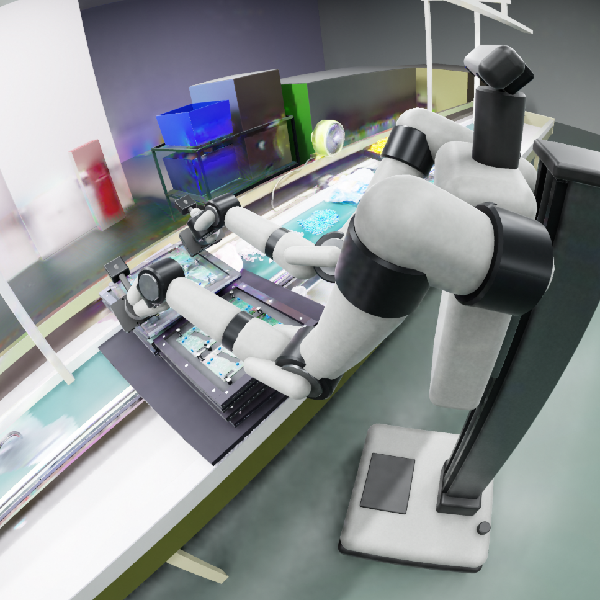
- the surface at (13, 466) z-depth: 62 cm
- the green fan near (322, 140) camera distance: 159 cm
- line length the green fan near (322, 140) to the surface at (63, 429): 153 cm
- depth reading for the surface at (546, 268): 25 cm
